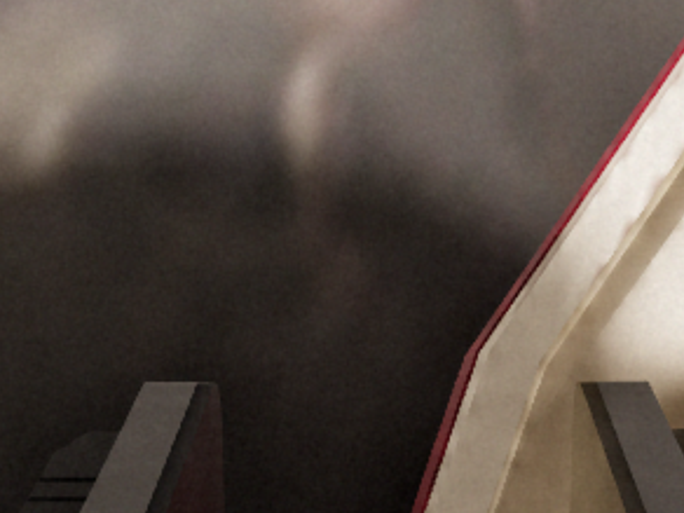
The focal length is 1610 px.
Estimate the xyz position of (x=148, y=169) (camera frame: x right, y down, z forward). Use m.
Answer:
(-0.024, -0.011, 0.203)

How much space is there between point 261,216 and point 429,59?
31 millimetres

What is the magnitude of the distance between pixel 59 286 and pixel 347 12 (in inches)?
2.03

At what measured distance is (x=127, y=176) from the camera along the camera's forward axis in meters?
0.202

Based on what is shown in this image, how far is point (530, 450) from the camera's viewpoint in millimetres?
202

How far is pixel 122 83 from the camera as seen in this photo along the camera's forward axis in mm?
204

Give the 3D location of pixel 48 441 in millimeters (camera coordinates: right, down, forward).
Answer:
(-35, 22, 195)

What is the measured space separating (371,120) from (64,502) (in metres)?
0.086

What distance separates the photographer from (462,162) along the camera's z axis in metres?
0.210

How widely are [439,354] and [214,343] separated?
2.9cm

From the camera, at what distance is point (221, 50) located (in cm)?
20.7

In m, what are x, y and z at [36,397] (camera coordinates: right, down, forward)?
(-0.036, 0.017, 0.195)

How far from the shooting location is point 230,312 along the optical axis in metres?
0.201

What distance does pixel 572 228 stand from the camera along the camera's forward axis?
5.79 inches

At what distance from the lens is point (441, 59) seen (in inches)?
8.37

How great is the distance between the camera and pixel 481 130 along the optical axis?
0.695 ft
